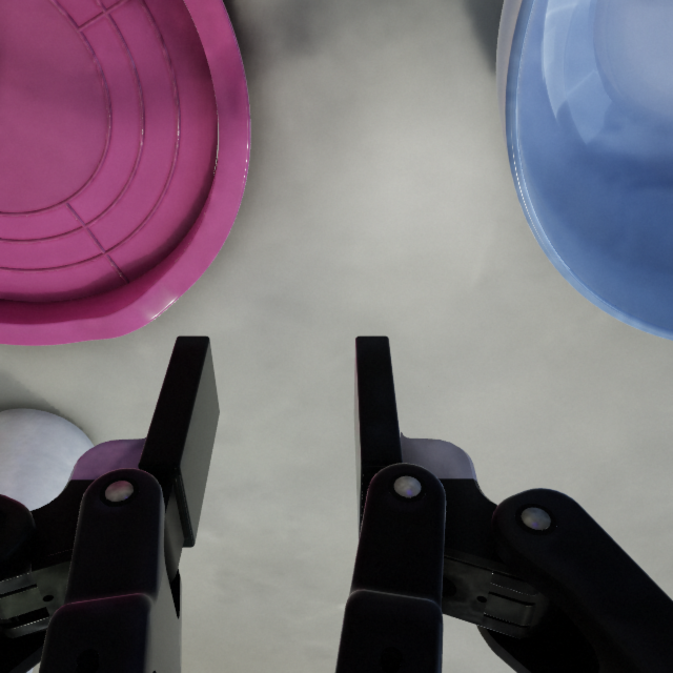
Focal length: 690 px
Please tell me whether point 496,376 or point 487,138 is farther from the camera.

Point 496,376

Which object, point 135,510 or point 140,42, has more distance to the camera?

Point 140,42

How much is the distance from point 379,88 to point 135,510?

164 mm

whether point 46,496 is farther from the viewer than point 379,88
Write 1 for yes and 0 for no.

1

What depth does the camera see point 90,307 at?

256 mm

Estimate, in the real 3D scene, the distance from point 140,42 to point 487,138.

114 mm

